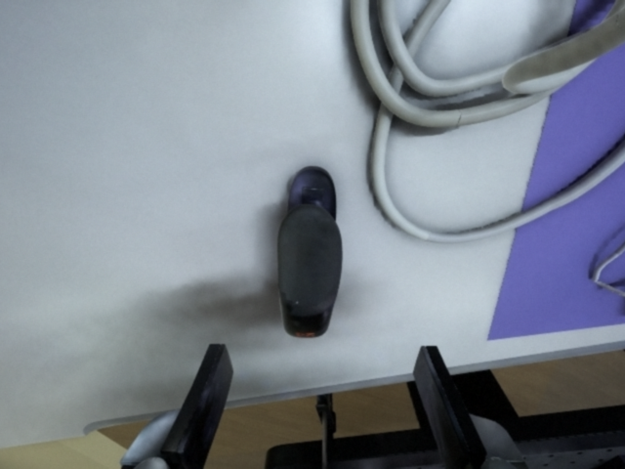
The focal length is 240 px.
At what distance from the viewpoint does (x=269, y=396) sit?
317 mm

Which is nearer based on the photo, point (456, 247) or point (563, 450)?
point (456, 247)

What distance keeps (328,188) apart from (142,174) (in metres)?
0.130

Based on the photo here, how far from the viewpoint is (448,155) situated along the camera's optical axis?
0.158m

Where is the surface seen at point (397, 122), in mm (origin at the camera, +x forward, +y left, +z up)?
(149, -55, 71)

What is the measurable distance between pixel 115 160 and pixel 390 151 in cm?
18.5

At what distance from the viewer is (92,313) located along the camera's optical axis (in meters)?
0.242

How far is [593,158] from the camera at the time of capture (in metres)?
0.155

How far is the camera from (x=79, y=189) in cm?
17.7

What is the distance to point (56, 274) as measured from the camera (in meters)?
0.218

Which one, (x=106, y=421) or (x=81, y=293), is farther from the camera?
(x=106, y=421)

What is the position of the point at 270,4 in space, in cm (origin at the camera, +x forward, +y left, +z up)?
(12.4, 2.0, 11.8)

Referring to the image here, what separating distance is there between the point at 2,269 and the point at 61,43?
7.95 inches

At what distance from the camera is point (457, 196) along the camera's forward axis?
0.566 ft

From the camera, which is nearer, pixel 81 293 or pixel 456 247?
pixel 456 247

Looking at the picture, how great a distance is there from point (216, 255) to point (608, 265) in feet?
1.122

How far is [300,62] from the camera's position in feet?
0.444
